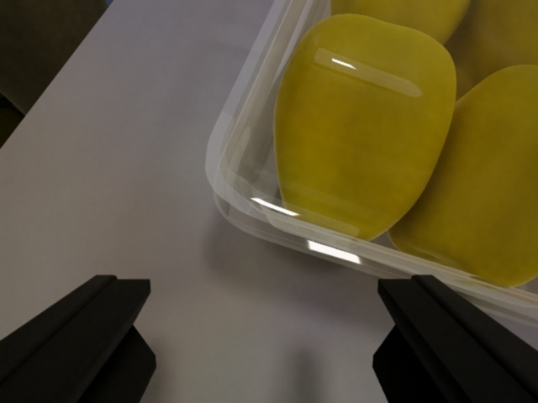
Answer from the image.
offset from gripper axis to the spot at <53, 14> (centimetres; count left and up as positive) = [19.3, 14.8]
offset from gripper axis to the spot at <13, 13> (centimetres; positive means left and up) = [21.3, 14.2]
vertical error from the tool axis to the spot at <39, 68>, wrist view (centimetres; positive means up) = 10.7
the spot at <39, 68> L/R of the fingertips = left
